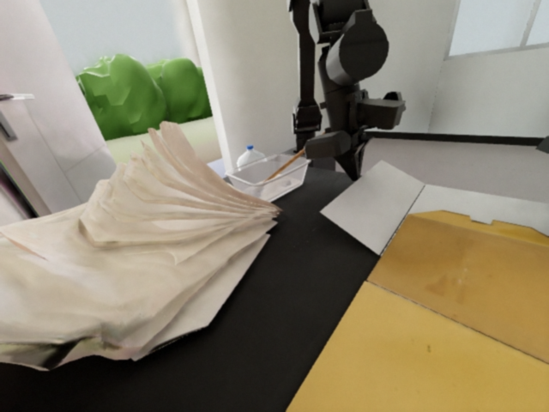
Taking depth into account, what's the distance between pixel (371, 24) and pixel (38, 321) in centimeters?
39.7
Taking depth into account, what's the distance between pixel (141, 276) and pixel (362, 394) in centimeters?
21.0
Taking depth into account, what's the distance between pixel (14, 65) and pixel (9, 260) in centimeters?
119.3
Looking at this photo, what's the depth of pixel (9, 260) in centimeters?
17.8
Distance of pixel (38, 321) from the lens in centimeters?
15.3
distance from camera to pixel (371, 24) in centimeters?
24.8
